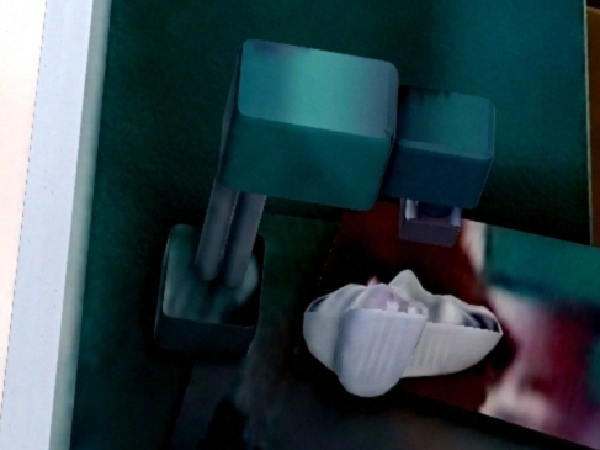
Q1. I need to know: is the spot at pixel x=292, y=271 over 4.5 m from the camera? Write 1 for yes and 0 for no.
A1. 0

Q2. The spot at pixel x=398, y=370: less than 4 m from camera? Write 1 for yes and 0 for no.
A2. 1

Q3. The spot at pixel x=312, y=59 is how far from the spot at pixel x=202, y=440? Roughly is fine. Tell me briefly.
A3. distance from the spot at pixel x=202, y=440 to the spot at pixel x=312, y=59 is roughly 0.3 m

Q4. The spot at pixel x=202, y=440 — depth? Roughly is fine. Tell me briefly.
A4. Along the camera's viewing axis, the spot at pixel x=202, y=440 is 2.2 m out.

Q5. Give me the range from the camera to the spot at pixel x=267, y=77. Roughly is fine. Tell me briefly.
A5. From the viewpoint of this photo, the spot at pixel x=267, y=77 is 2.0 m away.

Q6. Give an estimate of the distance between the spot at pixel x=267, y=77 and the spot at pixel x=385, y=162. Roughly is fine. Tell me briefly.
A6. Between the spot at pixel x=267, y=77 and the spot at pixel x=385, y=162, the distance is 0.1 m.

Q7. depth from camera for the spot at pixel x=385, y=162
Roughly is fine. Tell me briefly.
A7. Along the camera's viewing axis, the spot at pixel x=385, y=162 is 2.0 m out.

